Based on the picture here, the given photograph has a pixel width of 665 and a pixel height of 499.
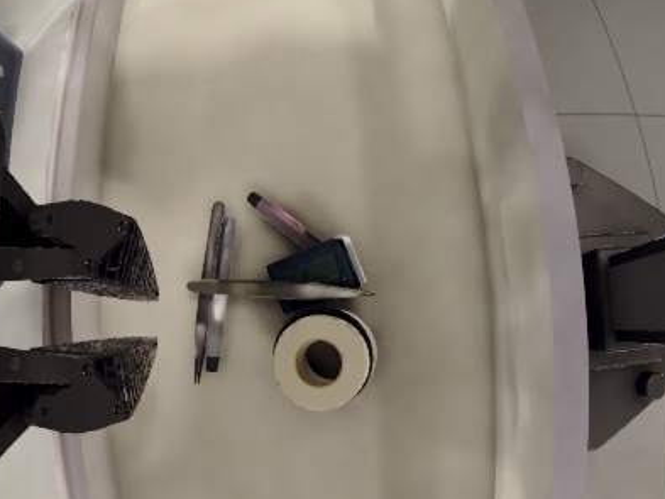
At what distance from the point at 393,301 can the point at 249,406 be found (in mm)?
111

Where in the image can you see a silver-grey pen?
[217, 301]

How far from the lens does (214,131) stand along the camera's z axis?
303 mm

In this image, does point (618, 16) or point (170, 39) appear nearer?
point (170, 39)

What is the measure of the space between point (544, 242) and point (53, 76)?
0.733 ft

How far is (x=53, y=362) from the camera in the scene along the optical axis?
0.102 metres

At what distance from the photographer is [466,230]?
0.872 feet

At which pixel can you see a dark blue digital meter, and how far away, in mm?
[339,256], 244 mm

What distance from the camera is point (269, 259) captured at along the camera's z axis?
0.922ft

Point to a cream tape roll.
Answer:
(330,396)

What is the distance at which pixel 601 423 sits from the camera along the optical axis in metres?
0.715

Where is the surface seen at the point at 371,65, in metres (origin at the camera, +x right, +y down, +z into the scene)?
(0.027, -0.127, 0.293)

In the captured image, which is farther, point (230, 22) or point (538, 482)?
point (230, 22)

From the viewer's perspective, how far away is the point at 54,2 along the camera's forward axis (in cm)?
18.3

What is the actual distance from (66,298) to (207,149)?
0.532ft

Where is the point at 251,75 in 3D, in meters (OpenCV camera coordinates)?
(-0.057, -0.127, 0.306)

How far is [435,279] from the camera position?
0.866ft

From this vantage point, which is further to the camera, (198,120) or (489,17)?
(198,120)

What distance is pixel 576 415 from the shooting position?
147 mm

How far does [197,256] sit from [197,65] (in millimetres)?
149
